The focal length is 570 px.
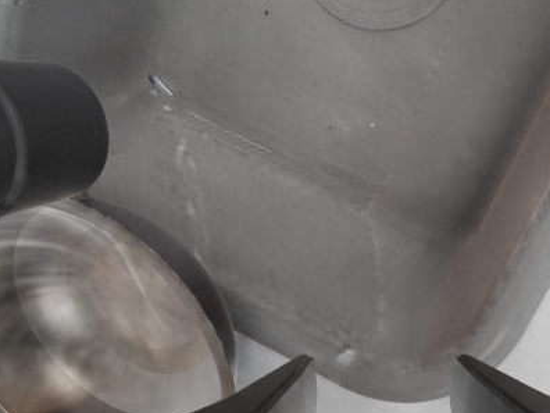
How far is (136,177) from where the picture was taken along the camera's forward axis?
0.692 ft

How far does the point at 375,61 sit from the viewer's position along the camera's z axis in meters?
0.211

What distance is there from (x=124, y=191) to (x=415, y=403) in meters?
0.117

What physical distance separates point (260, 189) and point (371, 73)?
0.061m

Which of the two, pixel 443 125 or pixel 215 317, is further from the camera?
pixel 443 125

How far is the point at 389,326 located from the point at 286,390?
4.14 inches

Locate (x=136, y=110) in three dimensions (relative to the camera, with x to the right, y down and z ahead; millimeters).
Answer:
(-53, -38, 240)

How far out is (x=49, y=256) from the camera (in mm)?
190

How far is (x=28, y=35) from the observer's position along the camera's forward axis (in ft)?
0.626

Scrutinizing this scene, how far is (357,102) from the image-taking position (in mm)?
217

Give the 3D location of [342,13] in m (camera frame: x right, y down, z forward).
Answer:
(0.026, -0.072, 0.212)

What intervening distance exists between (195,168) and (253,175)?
22 millimetres

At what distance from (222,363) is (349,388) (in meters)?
0.046

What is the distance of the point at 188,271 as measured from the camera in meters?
0.145

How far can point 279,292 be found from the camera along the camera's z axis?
180mm

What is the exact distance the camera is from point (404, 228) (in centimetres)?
21.7

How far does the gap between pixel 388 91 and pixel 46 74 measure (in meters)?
0.144

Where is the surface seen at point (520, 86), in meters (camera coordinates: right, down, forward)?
(0.087, -0.043, 0.192)

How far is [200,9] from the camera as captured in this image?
23.4 centimetres
